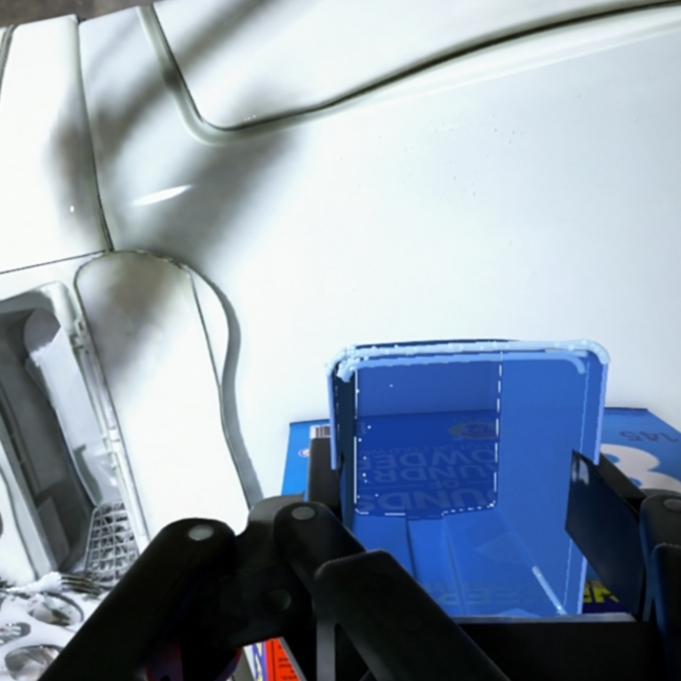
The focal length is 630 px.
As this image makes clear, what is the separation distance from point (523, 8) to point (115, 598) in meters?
0.486

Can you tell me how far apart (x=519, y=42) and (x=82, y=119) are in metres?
0.336

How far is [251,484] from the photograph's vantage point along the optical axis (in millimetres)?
514

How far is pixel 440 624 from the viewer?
80mm

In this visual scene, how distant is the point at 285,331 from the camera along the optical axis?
48.3cm

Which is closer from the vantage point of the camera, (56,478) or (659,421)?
(659,421)

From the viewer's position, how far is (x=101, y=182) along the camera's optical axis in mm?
464

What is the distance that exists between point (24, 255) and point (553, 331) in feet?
1.331

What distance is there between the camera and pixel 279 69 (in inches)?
18.35

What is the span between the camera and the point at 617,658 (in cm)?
8.4

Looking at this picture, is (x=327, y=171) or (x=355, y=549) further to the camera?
(x=327, y=171)

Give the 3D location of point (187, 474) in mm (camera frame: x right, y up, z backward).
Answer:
(-120, -105, -489)

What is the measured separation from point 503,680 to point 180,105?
18.75 inches

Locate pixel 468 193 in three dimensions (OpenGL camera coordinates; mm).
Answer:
(94, 108, -463)

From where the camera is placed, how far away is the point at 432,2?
1.541ft

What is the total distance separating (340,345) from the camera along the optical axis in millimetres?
487

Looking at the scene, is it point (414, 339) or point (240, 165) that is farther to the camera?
point (414, 339)
